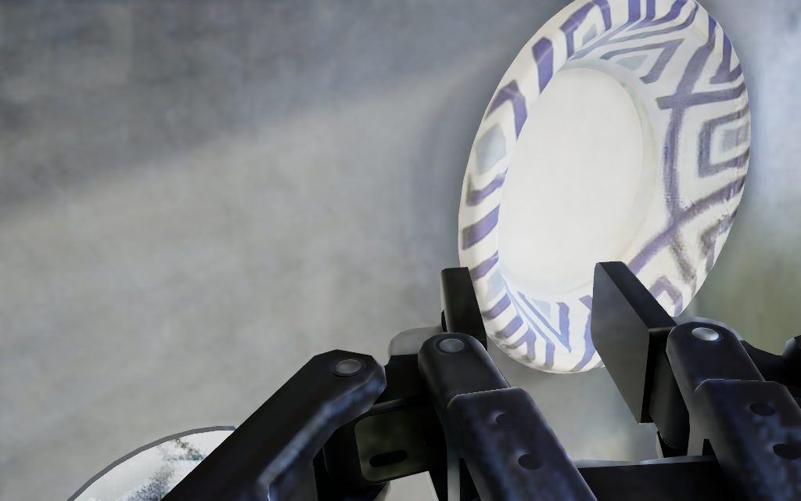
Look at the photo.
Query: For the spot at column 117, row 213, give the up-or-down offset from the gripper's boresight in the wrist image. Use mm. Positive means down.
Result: -9
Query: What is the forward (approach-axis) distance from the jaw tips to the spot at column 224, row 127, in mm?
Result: 63
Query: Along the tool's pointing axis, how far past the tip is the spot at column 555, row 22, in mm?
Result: 87
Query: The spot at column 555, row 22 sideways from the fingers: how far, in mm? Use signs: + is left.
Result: -22
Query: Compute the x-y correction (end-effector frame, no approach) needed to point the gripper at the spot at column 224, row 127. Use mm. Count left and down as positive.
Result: (86, -31)
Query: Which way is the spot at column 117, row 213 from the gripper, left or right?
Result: left
